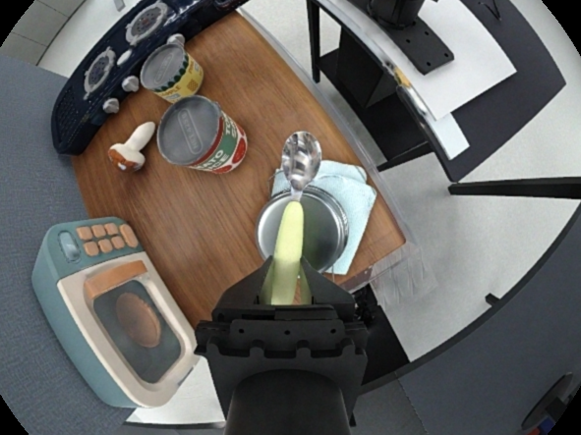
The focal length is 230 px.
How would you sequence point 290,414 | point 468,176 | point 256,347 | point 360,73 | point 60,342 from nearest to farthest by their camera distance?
point 290,414, point 256,347, point 60,342, point 360,73, point 468,176

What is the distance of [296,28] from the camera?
862 millimetres

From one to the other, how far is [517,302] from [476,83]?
0.301 metres

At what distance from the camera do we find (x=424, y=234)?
887 mm

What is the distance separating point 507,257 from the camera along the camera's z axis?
2.731 ft

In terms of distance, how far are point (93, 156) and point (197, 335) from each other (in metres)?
0.392

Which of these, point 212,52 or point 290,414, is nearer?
point 290,414

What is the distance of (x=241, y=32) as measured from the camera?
0.803 feet

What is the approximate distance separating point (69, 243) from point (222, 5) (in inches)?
13.56

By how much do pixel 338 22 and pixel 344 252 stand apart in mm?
313

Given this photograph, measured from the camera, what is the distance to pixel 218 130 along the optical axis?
0.178 meters

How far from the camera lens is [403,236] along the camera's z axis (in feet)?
0.811

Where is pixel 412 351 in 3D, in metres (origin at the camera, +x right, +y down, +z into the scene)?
(0.628, 0.682, 0.936)

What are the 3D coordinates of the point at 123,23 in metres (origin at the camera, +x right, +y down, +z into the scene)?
(-0.281, -0.332, 0.218)

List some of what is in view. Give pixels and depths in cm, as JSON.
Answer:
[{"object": "light blue folded cloth", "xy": [348, 186], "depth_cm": 23.8}, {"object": "tomato sauce can", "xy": [218, 136], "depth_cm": 18.2}, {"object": "teal toy microwave", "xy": [147, 345], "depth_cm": 20.4}, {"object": "toy mushroom", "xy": [123, 159], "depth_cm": 23.5}]

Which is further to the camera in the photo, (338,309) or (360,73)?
(360,73)

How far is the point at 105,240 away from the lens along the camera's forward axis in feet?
0.728

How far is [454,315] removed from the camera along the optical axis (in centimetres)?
89.5
